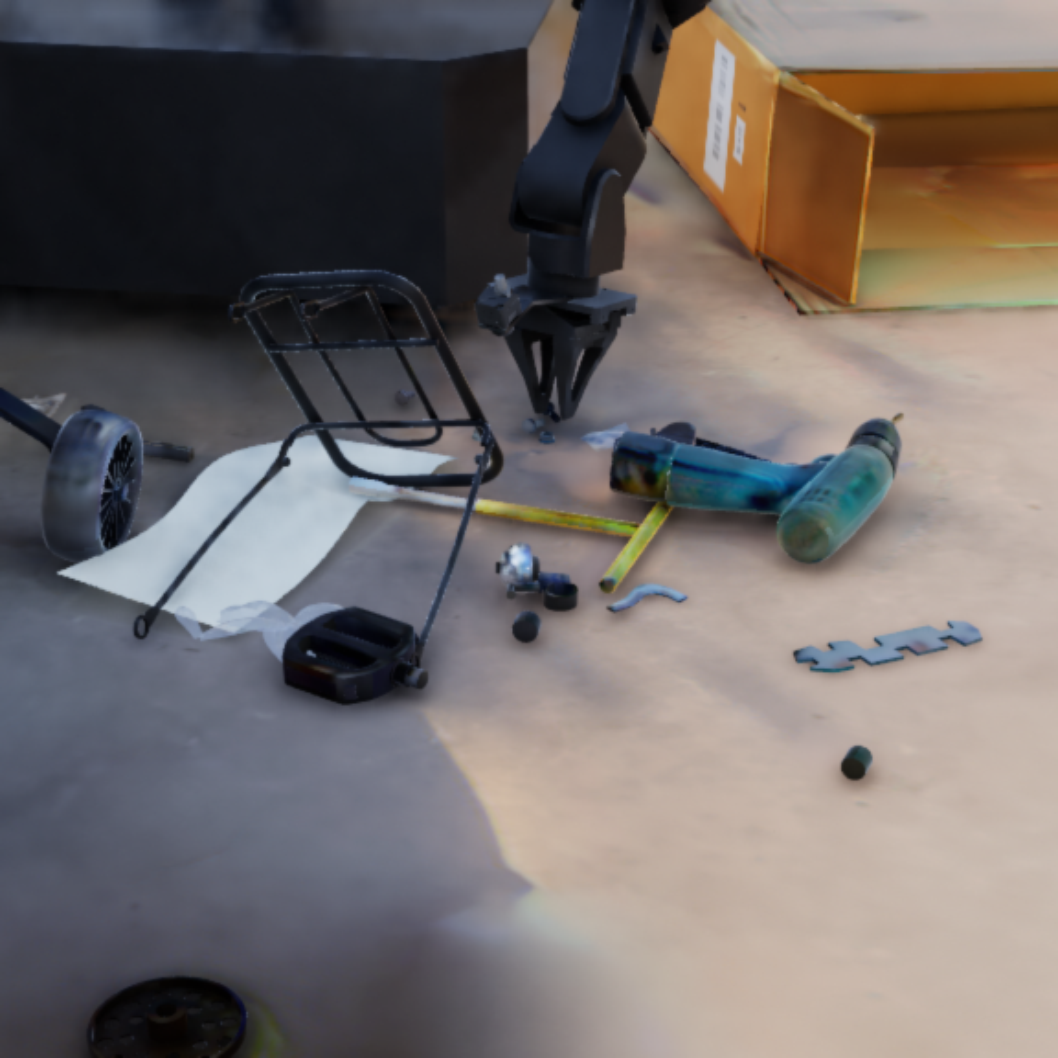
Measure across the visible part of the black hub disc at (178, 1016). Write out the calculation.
Actual size ≈ 7.3 cm
Opposite edges: (91, 1016), (245, 1016)
Apparent size = 245 - 91 = 154 px
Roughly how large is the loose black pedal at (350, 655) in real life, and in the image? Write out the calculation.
Actual size ≈ 8.6 cm
Opposite edges: (283, 671), (418, 640)
Apparent size = √((418 - 283)² + (671 - 640)²) = 139 px
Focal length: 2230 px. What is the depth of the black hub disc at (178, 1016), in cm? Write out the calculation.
Depth = focal length · actual size / apparent size = 2230 · 7.3 / 154 = 105.7 cm
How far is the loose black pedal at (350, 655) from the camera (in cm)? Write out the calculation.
Depth = focal length · actual size / apparent size = 2230 · 8.6 / 139 = 138.0 cm
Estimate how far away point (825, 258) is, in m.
2.060
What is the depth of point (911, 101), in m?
2.660
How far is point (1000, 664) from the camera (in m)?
1.441
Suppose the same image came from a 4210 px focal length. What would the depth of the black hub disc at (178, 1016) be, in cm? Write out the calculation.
Depth = focal length · actual size / apparent size = 4210 · 7.3 / 154 = 199.6 cm
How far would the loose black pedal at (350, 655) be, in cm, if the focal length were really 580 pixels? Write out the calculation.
Depth = focal length · actual size / apparent size = 580 · 8.6 / 139 = 35.9 cm
